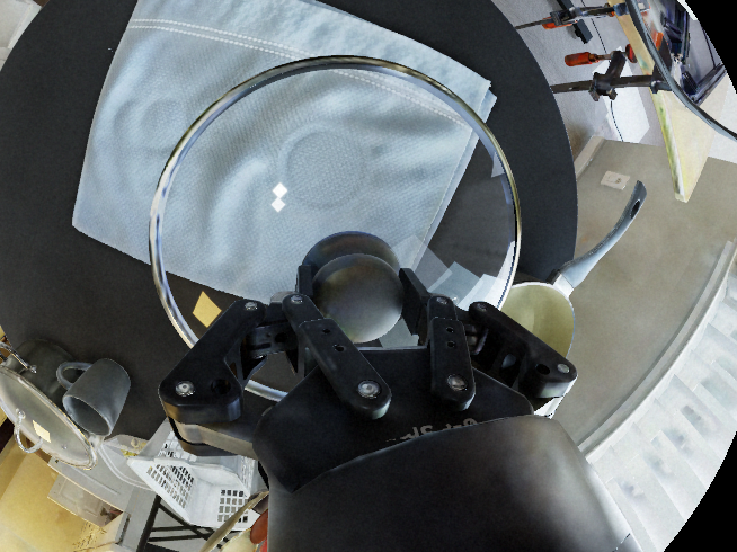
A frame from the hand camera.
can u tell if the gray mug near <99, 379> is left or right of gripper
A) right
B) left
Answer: B
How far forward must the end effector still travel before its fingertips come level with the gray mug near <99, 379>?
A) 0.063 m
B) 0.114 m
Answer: B
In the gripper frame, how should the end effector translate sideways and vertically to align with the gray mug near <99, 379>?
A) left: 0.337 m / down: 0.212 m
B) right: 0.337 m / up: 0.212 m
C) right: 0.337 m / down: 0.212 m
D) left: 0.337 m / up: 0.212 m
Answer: A
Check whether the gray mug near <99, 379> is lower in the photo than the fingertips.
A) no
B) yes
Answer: B
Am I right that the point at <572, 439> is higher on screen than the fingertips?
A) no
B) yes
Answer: A
